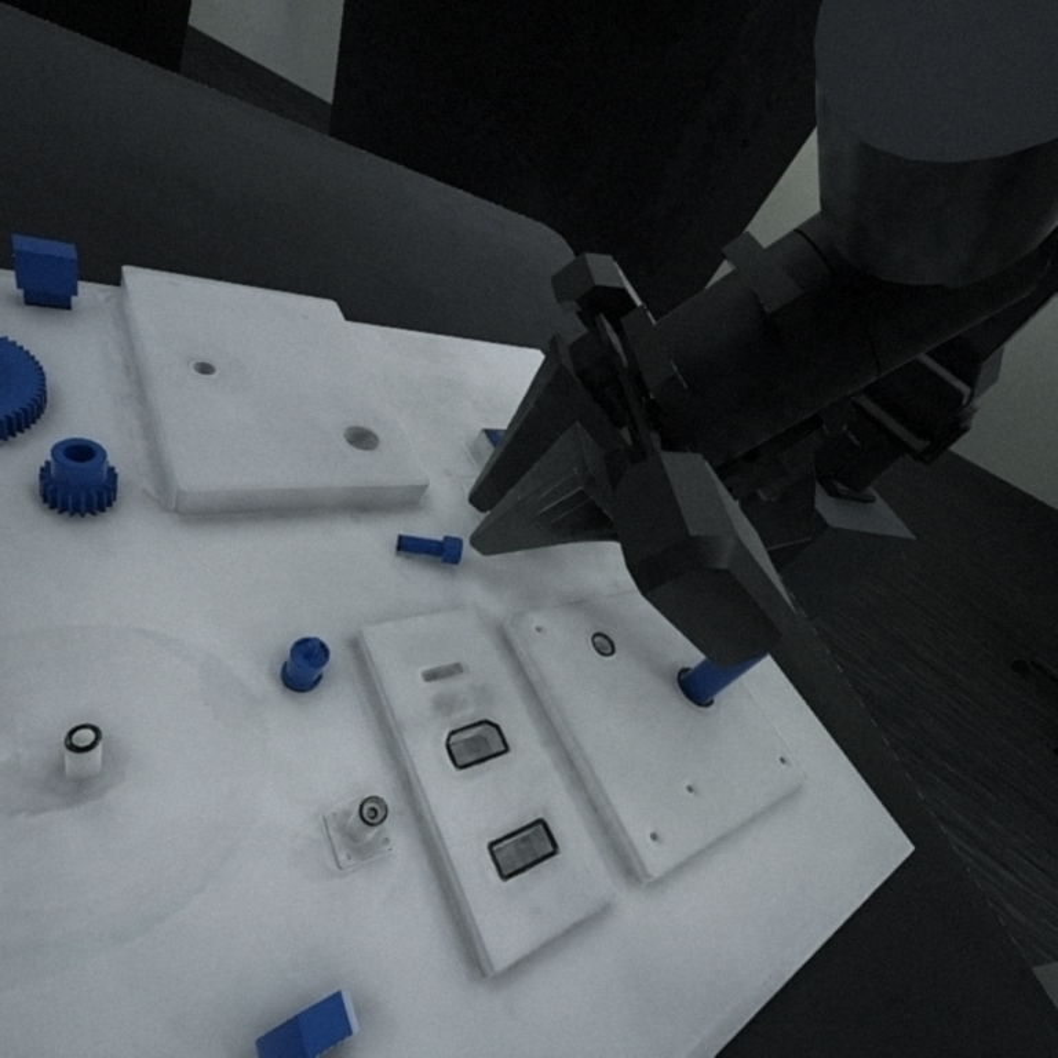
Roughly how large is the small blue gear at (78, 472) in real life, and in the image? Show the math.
Actual size ≈ 2.6 cm
Edges: (76, 512), (80, 438)
Size in the image = √((80 - 76)² + (512 - 438)²) = 74 px
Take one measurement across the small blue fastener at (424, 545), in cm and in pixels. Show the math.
Actual size ≈ 2.8 cm
Edges: (396, 541), (462, 552)
Size in the image = √((462 - 396)² + (552 - 541)²) = 67 px
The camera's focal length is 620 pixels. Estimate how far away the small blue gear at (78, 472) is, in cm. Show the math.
Depth = focal length × actual size / size in the image = 620 × 2.6 / 74 = 21.8 cm
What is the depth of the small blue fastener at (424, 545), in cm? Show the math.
Depth = focal length × actual size / size in the image = 620 × 2.8 / 67 = 25.9 cm
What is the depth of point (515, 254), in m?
0.616
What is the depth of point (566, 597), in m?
0.300
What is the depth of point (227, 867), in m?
0.167
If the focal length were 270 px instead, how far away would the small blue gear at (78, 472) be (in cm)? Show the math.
Depth = focal length × actual size / size in the image = 270 × 2.6 / 74 = 9.5 cm
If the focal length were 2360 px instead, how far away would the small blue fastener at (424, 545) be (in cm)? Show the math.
Depth = focal length × actual size / size in the image = 2360 × 2.8 / 67 = 98.6 cm
